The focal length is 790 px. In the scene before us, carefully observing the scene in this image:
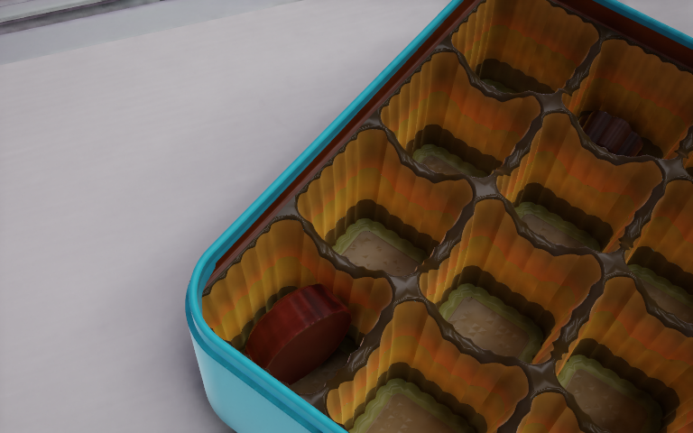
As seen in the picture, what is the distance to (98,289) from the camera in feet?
0.888

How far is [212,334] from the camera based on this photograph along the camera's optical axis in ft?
0.650

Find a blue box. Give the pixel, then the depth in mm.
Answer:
[244, 408], 218 mm

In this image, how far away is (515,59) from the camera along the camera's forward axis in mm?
310

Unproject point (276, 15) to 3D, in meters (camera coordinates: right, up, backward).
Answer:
(-0.031, 0.088, -0.347)

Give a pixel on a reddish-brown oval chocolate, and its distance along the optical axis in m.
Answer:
[312, 324], 0.231 m

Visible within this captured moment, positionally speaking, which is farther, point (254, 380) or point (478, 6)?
point (478, 6)

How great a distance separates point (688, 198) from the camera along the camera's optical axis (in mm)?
249

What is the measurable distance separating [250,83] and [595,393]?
7.00 inches

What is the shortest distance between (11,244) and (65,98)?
0.068m

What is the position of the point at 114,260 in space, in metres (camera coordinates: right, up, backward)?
(-0.081, -0.015, -0.277)

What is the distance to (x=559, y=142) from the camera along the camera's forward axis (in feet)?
0.874

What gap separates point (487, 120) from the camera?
0.280 meters

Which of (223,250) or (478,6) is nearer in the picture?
(223,250)

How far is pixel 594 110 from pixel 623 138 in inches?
0.91

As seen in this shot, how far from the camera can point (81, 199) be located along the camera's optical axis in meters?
0.290

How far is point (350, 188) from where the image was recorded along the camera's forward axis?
0.265m

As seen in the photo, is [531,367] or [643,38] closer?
[531,367]

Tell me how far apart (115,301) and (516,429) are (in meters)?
0.140
